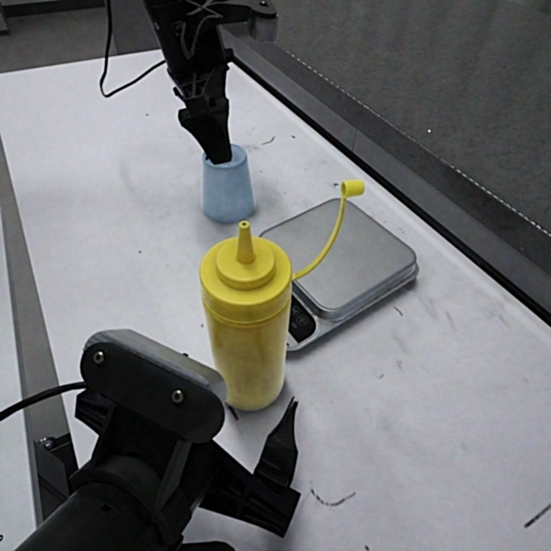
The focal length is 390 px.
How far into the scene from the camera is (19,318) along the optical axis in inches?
51.04

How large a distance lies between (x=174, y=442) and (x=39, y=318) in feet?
4.39

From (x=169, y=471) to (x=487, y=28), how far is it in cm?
96.1

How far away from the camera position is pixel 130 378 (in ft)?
0.62

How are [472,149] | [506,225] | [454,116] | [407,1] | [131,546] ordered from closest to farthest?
[131,546] → [506,225] → [472,149] → [454,116] → [407,1]

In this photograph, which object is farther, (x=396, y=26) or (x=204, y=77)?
(x=396, y=26)

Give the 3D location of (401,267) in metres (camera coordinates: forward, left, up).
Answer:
(0.430, -0.138, 0.009)

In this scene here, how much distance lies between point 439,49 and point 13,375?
80.7cm

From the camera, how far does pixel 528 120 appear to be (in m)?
0.54

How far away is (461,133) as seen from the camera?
1.669 ft

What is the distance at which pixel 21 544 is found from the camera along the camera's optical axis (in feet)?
0.56

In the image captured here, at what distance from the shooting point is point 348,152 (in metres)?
0.67

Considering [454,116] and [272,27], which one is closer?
[272,27]

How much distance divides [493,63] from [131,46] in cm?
165.6

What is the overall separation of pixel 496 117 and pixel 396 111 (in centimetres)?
13.8

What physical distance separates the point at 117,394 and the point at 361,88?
1.837ft

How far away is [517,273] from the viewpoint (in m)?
0.45

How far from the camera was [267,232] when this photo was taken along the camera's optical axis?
0.46m

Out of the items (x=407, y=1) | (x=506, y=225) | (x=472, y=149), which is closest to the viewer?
(x=506, y=225)

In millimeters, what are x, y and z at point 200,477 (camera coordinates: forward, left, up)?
(220, 42, -114)

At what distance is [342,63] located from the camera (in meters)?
0.65

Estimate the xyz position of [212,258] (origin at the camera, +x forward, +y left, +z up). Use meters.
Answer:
(0.259, 0.042, 0.012)
